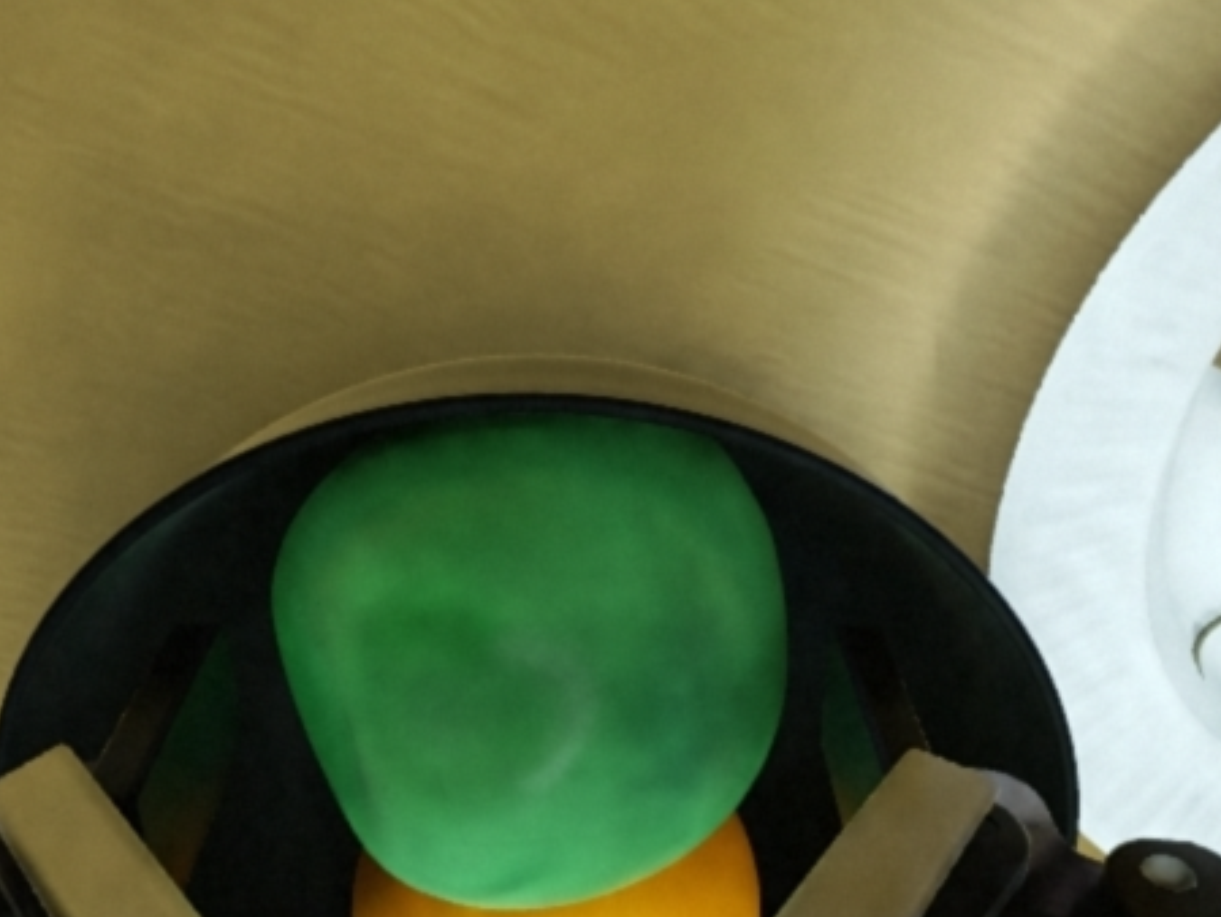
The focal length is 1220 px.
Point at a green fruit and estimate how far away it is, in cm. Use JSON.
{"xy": [500, 581], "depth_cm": 15.0}
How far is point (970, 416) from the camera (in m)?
0.233
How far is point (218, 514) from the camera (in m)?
0.207
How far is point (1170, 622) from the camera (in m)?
0.248
